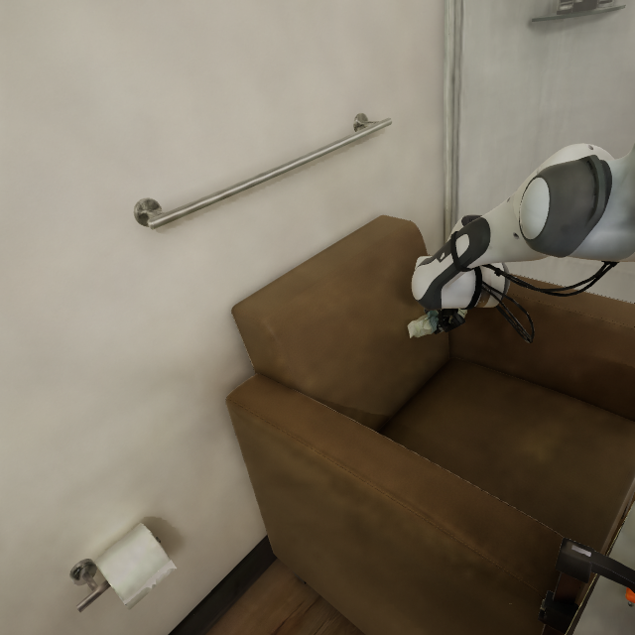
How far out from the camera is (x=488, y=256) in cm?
75.0

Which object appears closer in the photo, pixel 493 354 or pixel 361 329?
pixel 361 329

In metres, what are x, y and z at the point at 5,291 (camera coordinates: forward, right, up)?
(0.727, -0.470, 0.040)

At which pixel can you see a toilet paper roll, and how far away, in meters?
(130, 578), 0.926 meters

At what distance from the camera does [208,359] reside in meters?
1.061

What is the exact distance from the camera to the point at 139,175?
32.55 inches

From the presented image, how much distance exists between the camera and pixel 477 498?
75.8cm

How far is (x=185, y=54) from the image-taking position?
824 mm

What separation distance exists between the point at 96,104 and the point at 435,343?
39.14 inches

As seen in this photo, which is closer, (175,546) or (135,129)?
(135,129)

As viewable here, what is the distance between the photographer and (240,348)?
1.122 m

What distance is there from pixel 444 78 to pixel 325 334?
2.890 ft

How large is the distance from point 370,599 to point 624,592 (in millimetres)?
661

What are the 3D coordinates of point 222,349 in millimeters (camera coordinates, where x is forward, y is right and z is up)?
(1082, -213, -72)

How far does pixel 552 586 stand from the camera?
0.645 meters

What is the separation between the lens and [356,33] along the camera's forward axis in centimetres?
110.4

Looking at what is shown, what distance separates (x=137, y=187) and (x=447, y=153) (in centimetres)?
104.3

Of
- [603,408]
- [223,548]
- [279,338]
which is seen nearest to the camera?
[279,338]
